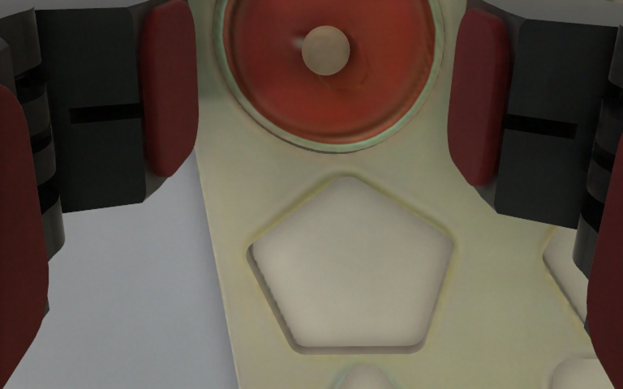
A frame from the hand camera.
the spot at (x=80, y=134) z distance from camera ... 0.124 metres
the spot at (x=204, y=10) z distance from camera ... 0.186 metres
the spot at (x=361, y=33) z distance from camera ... 0.185 metres
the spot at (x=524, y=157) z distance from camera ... 0.127 metres
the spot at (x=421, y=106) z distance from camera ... 0.192 metres
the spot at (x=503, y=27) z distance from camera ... 0.125 metres
